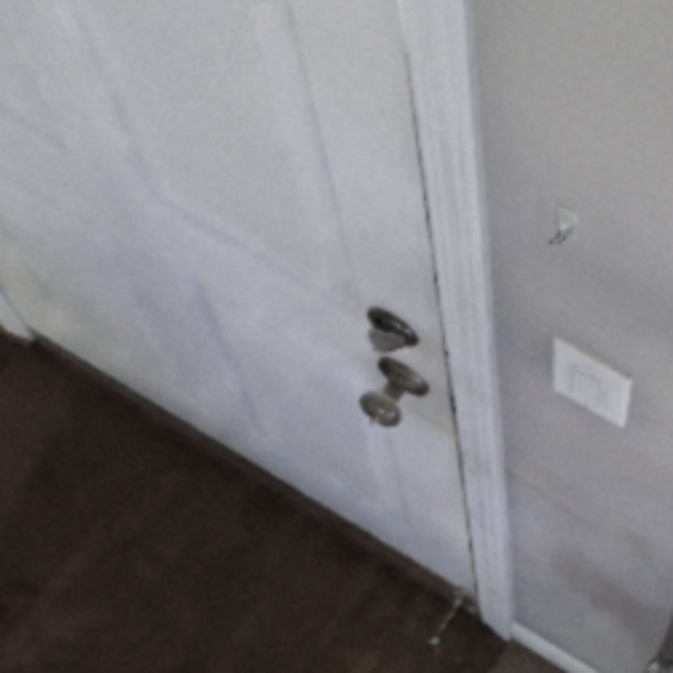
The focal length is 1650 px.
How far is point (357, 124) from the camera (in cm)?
136.6
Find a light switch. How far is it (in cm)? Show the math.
Pixel: (564, 371)
Opposite edges: (552, 359), (629, 403)
Size in pixels = √((629 - 552)² + (403 - 359)²) = 89 px
Real size ≈ 8.3 cm
Depth = focal length · real size / size in pixels = 1650 · 8.3 / 89 = 153.9 cm
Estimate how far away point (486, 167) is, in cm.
127.3
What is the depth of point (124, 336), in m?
2.504
